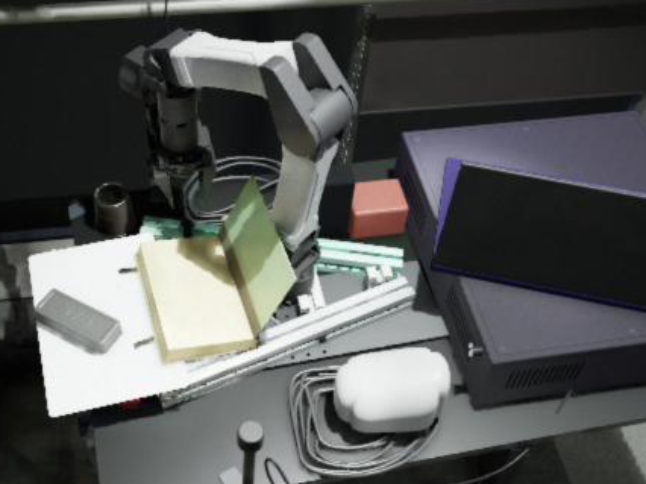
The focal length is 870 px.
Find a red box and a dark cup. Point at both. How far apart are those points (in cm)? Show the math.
Red box: pixel (378, 217), depth ~ 144.2 cm
Dark cup: pixel (108, 211), depth ~ 142.9 cm
Offset in the image plane ~ 44.6 cm
Depth offset = 144.2 - 142.9 = 1.3 cm
Straight-line distance = sqrt(offset in the image plane**2 + depth offset**2) = sqrt(44.6**2 + 1.3**2) = 44.6 cm
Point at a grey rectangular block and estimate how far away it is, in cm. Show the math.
Location: (88, 326)
Opposite edges: (39, 302), (116, 340)
Span in pixels = sqrt((116 - 39)**2 + (340 - 302)**2) = 86 px
True span ~ 13.1 cm
Depth = focal length * true span / span in pixels = 870 * 13.1 / 86 = 132.5 cm
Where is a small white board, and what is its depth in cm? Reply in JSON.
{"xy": [141, 377], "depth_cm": 123.9}
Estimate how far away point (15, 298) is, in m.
2.57
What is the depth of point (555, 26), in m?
2.36
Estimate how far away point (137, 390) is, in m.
1.23
